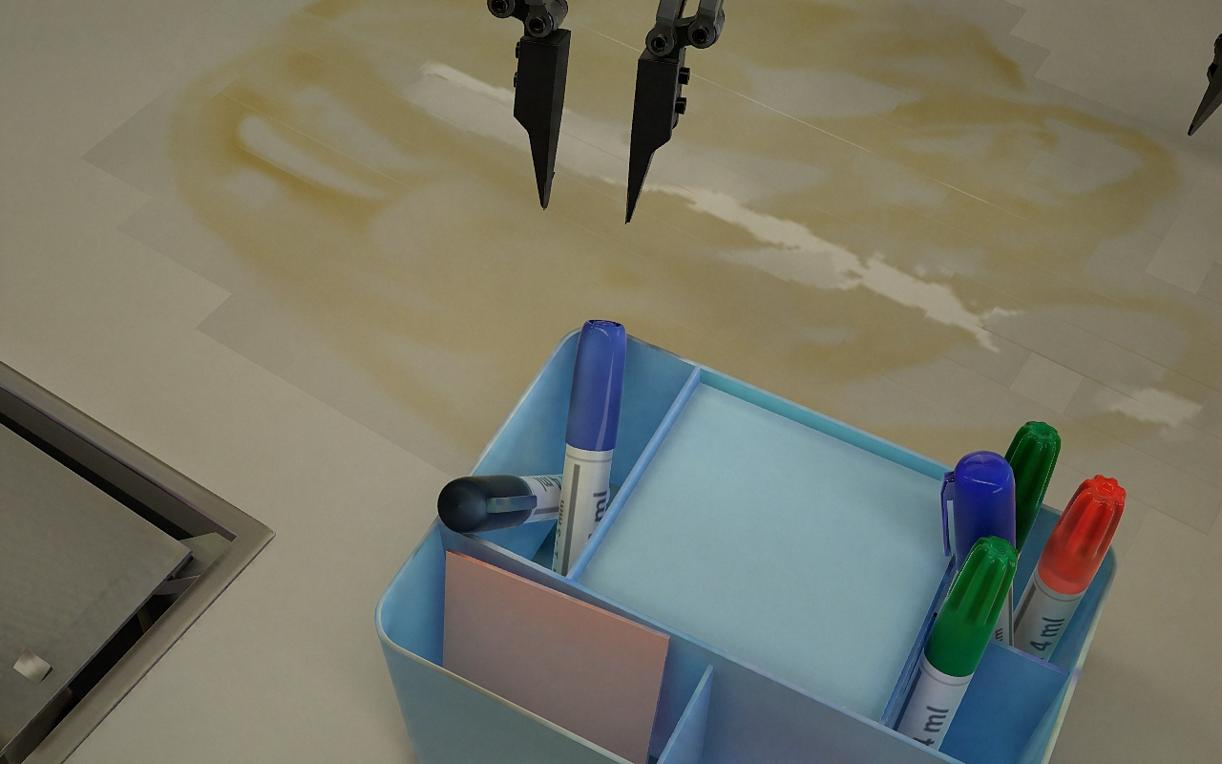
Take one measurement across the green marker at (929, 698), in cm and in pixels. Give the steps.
True span ≈ 1.7 cm
Endpoints: (906, 687), (956, 711)
Span in the image = √((956 - 906)² + (711 - 687)²) = 55 px
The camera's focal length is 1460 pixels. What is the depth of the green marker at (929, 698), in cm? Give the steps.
Depth = focal length · true span / span in the image = 1460 · 1.7 / 55 = 45.1 cm
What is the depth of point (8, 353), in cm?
63.0
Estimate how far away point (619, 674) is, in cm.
46.1
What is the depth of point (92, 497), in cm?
58.1
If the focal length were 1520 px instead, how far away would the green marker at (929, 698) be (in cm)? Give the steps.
Depth = focal length · true span / span in the image = 1520 · 1.7 / 55 = 47.0 cm
